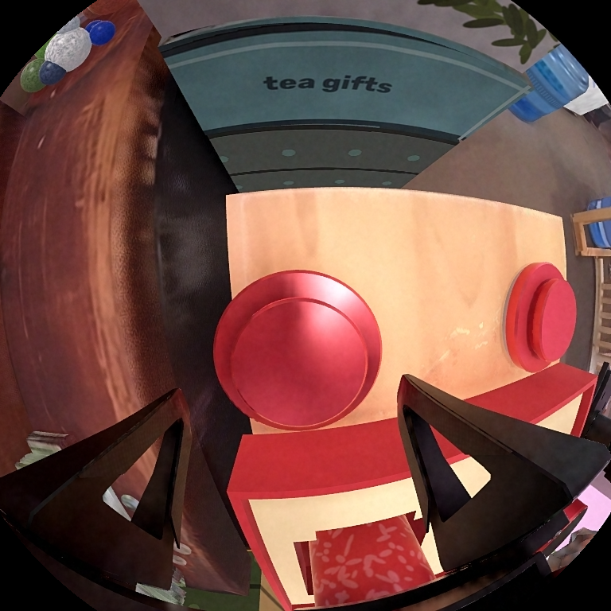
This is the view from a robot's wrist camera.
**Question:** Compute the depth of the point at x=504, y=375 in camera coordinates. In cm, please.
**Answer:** 16.8 centimeters.

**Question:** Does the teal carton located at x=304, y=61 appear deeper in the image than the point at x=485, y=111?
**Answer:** No.

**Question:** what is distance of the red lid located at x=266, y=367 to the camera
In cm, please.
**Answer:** 11.8 centimeters.

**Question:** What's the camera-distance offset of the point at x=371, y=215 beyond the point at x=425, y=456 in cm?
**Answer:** 7.4 centimeters.

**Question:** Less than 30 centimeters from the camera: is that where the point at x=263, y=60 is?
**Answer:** Yes.

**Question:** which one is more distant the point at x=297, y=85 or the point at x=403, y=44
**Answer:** The point at x=297, y=85.

